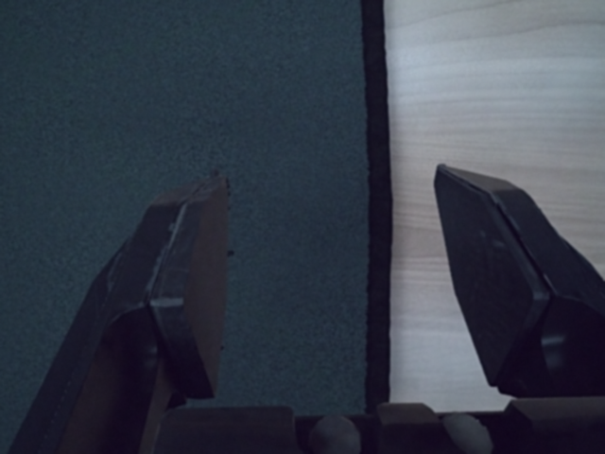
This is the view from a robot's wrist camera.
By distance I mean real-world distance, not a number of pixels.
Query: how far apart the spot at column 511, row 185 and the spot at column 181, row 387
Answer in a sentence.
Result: The spot at column 511, row 185 and the spot at column 181, row 387 are 73 millimeters apart.
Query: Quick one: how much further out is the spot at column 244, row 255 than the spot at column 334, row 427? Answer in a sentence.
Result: The distance from the camera to the spot at column 244, row 255 exceeds that to the spot at column 334, row 427 by 151 millimeters.
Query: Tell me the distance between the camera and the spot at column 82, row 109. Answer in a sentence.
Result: The camera's distance to the spot at column 82, row 109 comes out to 189 millimeters.
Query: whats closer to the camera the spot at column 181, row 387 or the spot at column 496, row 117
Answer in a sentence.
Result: Measured from the camera, the closer of the spot at column 181, row 387 and the spot at column 496, row 117 is the spot at column 181, row 387.
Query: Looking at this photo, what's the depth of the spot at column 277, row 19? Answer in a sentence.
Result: The camera sees the spot at column 277, row 19 at a depth of 188 millimeters.
